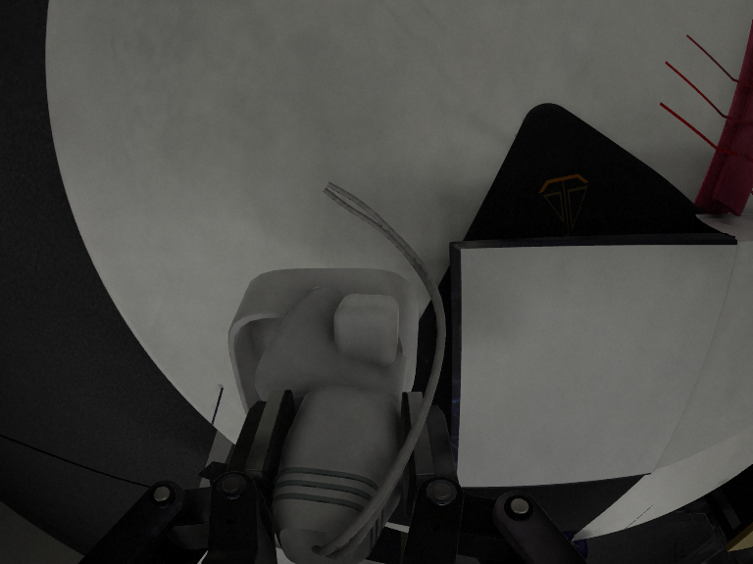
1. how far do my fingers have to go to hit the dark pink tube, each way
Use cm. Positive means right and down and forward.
(28.1, -9.6, 12.2)
